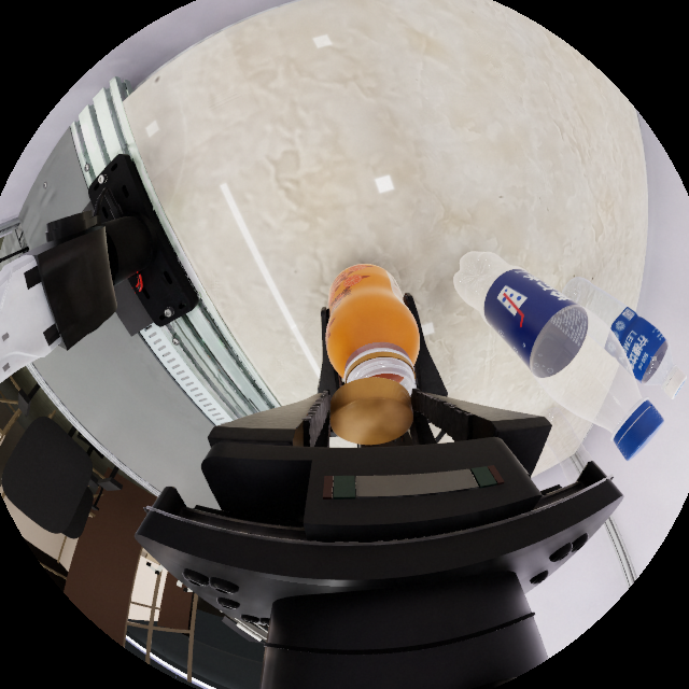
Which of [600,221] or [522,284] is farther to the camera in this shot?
[600,221]

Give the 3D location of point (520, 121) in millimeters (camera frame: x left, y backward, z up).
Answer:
(-182, -150, 231)

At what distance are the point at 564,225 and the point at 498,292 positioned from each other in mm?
190

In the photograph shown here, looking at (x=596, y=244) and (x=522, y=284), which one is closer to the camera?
(x=522, y=284)

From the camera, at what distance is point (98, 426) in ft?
1.25

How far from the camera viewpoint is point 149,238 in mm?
187

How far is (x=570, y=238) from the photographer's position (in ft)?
0.72

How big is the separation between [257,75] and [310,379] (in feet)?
1.11

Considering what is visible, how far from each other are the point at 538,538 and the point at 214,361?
1.127ft

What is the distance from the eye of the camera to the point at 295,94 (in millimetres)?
146

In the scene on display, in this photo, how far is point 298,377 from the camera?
31.4cm

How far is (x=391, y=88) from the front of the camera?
14.6 centimetres

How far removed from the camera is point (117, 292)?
22.8 centimetres

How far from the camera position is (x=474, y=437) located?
0.06 meters

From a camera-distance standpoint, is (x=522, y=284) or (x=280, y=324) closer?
(x=522, y=284)

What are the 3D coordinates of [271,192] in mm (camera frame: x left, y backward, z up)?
(65, -198, 137)

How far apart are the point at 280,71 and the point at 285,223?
0.15 meters
